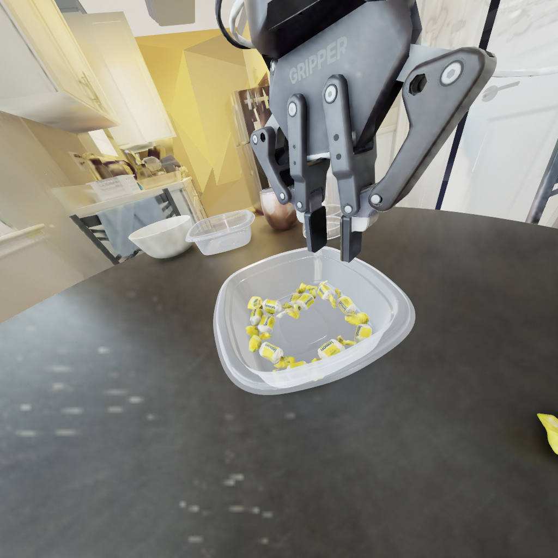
<question>What depth does the camera see the sweet at (x=305, y=299) at, in inches?</question>
<answer>Around 9.1 in</answer>
<question>Estimate the distance that separates the sweet at (x=305, y=299) and point (x=360, y=427). [inches]</question>
<answer>Around 5.1 in</answer>
<question>Identify whichever of point (x=401, y=485) and the empty clear container at (x=219, y=234) lies farther from the camera.</question>
<answer>The empty clear container at (x=219, y=234)</answer>
<question>Check the photo: how much farther is the white bowl at (x=171, y=231) than point (x=360, y=427), in inches?</question>
<answer>Around 12.5 in</answer>
<question>what is distance of point (x=340, y=476) to the camera
[inches]</question>
<answer>Around 4.5 in</answer>
<question>Find the depth of point (x=151, y=399). [inches]</question>
<answer>Around 7.2 in</answer>
<question>dist the empty clear container at (x=219, y=234) to the white bowl at (x=171, y=231), in inches?</question>
<answer>Around 5.5 in</answer>
<question>Estimate the distance from the camera to point (x=370, y=83). [inches]</question>
<answer>Around 3.2 in</answer>
